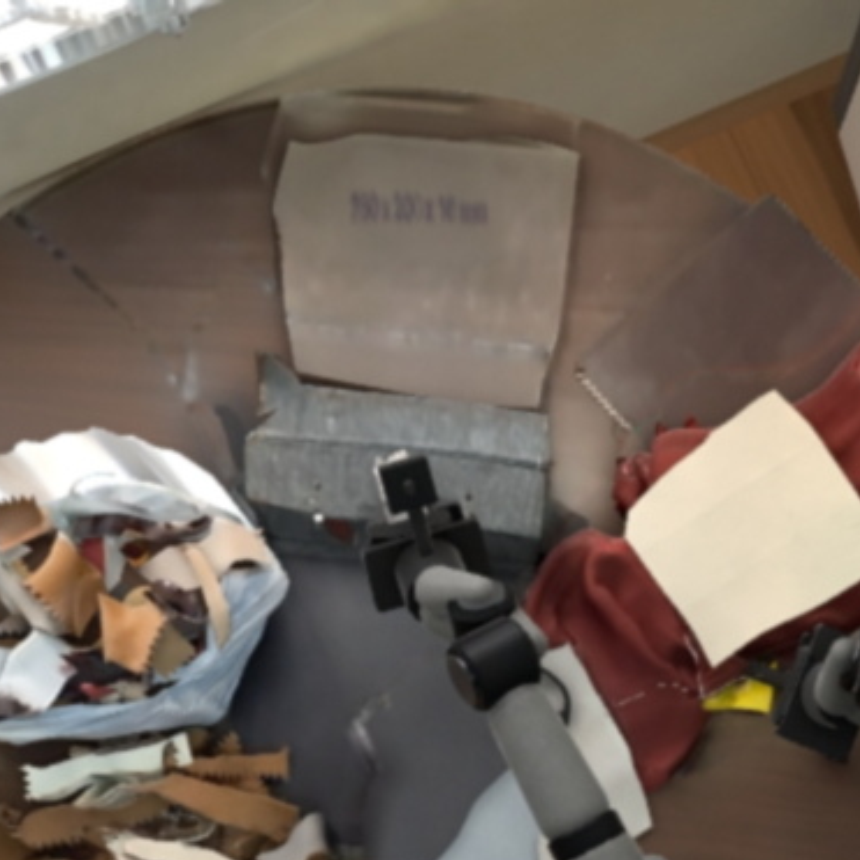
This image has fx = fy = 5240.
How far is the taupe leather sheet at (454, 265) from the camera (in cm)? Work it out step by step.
True span ≈ 25.2 cm
Edges: (280, 244), (565, 280)
Span in pixels = √((565 - 280)² + (280 - 244)²) = 287 px
Depth = focal length · true span / span in pixels = 5240 · 25.2 / 287 = 460.1 cm
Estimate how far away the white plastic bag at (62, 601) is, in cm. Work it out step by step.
True span ≈ 25.4 cm
Edges: (42, 443), (80, 739)
Span in pixels = √((80 - 42)² + (739 - 443)²) = 298 px
Depth = focal length · true span / span in pixels = 5240 · 25.4 / 298 = 446.6 cm
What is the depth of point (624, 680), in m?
4.520
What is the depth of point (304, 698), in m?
4.534
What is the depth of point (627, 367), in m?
4.597
